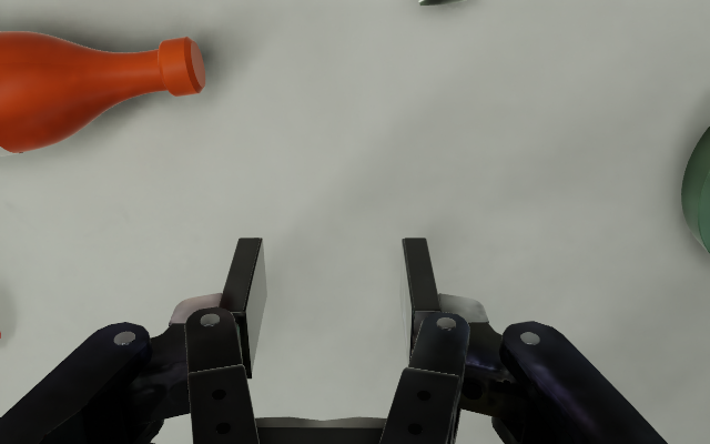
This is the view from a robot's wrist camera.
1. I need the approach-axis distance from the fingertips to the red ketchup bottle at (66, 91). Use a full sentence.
The fingertips would draw level with the red ketchup bottle at (66, 91) after a forward move of 0.8 cm.
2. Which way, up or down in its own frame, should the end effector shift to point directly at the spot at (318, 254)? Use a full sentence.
In the gripper's frame, pointing straight at the spot at (318, 254) requires the gripper to move down.
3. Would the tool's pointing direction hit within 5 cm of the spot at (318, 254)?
Yes
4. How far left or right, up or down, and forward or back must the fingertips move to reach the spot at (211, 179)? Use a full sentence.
The displacement from the fingertips to the spot at (211, 179) in the end-effector frame is 4.3 cm left, 1.1 cm up and 3.7 cm forward.
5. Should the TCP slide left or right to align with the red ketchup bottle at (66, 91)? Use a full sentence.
With respect to the fingers, the red ketchup bottle at (66, 91) is located on the left.
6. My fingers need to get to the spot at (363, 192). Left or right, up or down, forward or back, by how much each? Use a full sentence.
The end effector reaches the spot at (363, 192) with its fingertips after moving 0.9 cm right, 0.5 cm up and 3.9 cm forward.
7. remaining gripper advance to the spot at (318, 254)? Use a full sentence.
The remaining forward travel before the fingers are even with the spot at (318, 254) is 3.9 cm.
